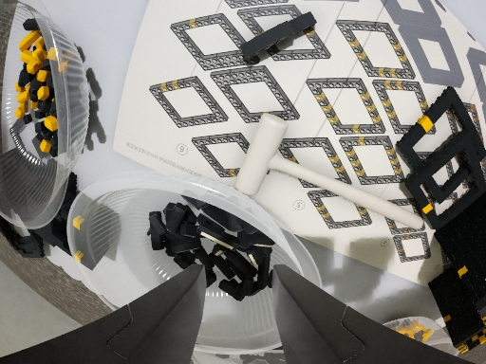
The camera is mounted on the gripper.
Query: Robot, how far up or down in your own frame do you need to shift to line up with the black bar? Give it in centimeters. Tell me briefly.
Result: Roughly 9.4 centimetres up.
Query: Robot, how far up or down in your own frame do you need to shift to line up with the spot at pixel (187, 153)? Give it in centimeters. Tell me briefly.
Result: Roughly 2.5 centimetres up.
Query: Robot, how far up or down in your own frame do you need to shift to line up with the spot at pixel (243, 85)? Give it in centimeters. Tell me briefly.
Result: Roughly 6.6 centimetres up.
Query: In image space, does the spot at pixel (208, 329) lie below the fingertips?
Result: Yes.
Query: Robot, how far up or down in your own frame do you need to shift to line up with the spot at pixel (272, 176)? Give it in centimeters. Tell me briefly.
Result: Roughly 1.1 centimetres up.
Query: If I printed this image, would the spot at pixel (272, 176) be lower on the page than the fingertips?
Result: No.
